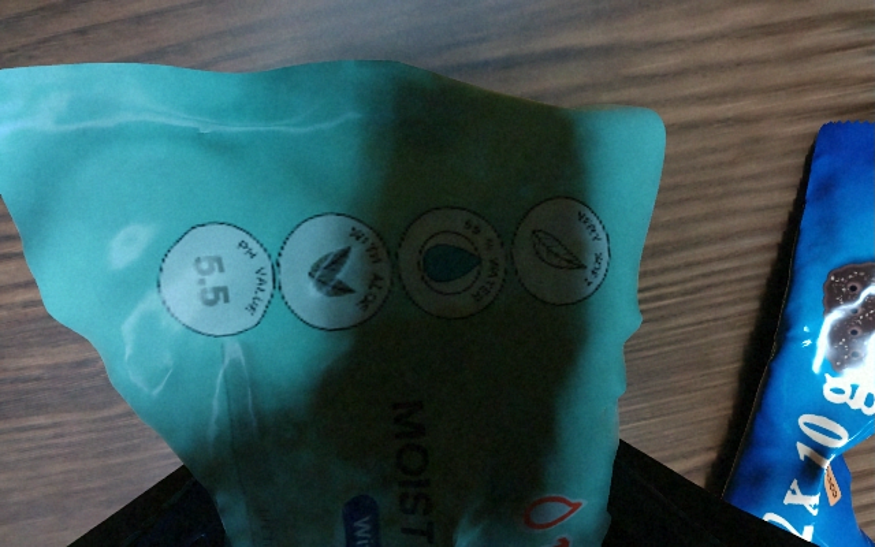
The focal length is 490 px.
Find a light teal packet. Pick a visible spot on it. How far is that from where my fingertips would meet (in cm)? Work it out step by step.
Where the fingertips would meet: at (407, 464), depth ≈ 9.5 cm
Light teal packet: at (253, 307), depth ≈ 6.1 cm
Forward = object depth - fingertip depth = 6.1 - 9.5 = -3.4 cm
Right of the fingertips ≈ -1.7 cm
Down from the fingertips ≈ -3.3 cm
Straight-line distance = sqrt(forward^2 + right^2 + down^2) = sqrt((-3.4)^2 + (-1.7)^2 + (-3.3)^2) = 5.0 cm
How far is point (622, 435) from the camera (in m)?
0.196
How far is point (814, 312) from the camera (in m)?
0.161
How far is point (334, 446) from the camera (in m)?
0.062
